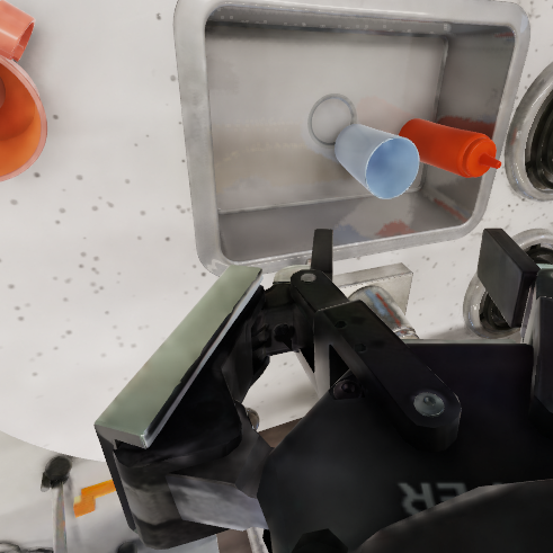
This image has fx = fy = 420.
what's the real distance the cup @ x=378, y=153 to the red bottle @ x=446, y=155
[cm] Digits only.
6.3
how long is the cup @ x=378, y=153
[cm] Digits only.
7.5
How far should the jaws open to grab the cup @ x=378, y=153? [cm] Digits only.
4.5
